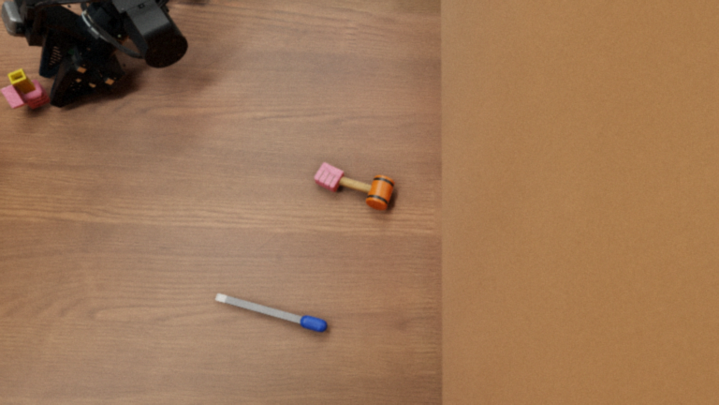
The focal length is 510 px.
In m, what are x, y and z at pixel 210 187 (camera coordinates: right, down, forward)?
(-0.198, -0.020, 0.673)

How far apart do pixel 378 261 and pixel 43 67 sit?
529 millimetres

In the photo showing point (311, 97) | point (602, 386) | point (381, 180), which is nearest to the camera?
point (602, 386)

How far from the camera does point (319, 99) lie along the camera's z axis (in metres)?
0.731

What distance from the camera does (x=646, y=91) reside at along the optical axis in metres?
0.227

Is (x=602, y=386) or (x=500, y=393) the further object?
(x=500, y=393)

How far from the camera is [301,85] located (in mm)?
738

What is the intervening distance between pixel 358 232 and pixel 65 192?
38.3 cm

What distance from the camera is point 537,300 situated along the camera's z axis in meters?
0.332

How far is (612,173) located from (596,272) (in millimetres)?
50

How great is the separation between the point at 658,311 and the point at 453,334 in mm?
367

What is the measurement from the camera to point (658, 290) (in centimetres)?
20.8

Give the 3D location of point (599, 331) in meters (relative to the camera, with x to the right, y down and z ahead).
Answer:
(0.119, 0.064, 0.252)

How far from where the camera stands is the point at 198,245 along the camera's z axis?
644 millimetres

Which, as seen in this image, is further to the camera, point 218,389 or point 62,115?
point 62,115

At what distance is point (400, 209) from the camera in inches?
26.63

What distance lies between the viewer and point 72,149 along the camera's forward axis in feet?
2.237
